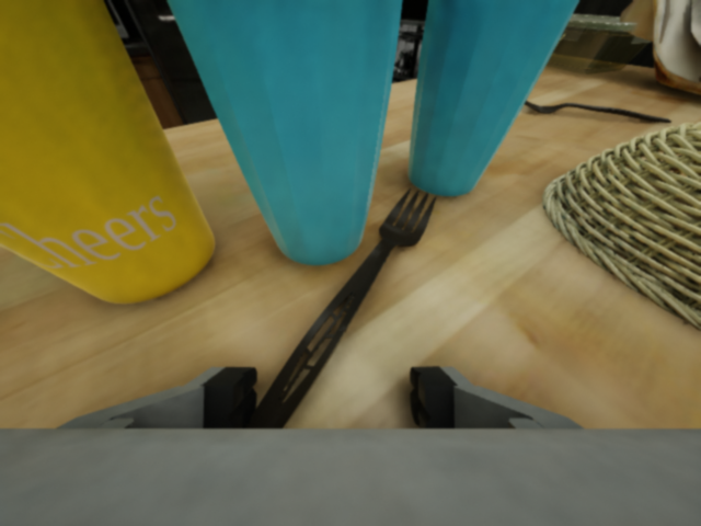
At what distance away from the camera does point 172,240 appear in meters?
0.103

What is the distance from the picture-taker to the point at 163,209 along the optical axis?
95mm

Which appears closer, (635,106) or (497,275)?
(497,275)

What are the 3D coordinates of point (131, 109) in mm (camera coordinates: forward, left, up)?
(77, 72, 51)

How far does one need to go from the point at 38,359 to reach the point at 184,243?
0.071 meters

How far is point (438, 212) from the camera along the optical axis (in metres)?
0.160

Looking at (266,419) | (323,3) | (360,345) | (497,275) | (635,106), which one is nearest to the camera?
(323,3)

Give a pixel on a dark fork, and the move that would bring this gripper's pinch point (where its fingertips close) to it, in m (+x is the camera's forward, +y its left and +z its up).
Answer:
[653,118], offset (0.179, -0.350, 0.209)

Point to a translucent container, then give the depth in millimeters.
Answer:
[610, 54], 394 millimeters

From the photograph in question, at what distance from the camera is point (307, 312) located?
110 millimetres

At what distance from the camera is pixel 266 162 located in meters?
0.079

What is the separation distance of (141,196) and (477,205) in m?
0.185

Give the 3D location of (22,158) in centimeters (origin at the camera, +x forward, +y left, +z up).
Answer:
(6.0, 8.5, 2.7)

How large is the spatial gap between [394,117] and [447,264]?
0.228 m

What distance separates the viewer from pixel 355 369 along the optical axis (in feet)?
0.306

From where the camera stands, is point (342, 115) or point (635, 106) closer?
point (342, 115)

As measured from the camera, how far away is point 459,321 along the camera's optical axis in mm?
107

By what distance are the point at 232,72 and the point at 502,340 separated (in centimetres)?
13.4

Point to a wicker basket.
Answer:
[689, 145]

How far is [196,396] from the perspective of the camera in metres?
0.065
